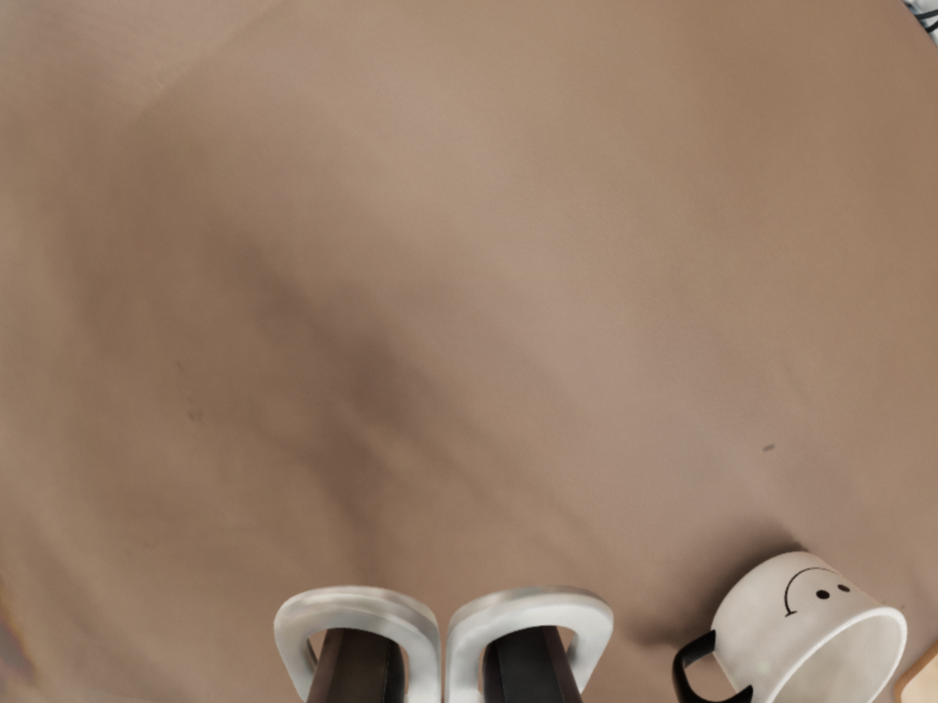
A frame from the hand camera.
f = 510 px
1. Along the viewing direction, how far away is the white mug at 786,662, in inches? Round it.
6 inches
2. What horizontal-and-vertical displacement aligns the gripper with the white mug at 786,662?
A) 6 inches to the left / 3 inches down B) 6 inches to the right / 3 inches down C) 6 inches to the right / 3 inches up D) 6 inches to the left / 3 inches up
B)
3. Along the approach direction, how far is point 359,40 past the fingertips?
A) 1 inch B) 6 inches C) 3 inches
B)
4. need to line up on point 528,96, how much each way
A) 2 inches to the left / 7 inches down B) 2 inches to the left / 7 inches up C) 2 inches to the right / 7 inches down D) 2 inches to the right / 7 inches up
D)
5. so is point 359,40 left of the tool tip or what
A) Yes B) No
A)
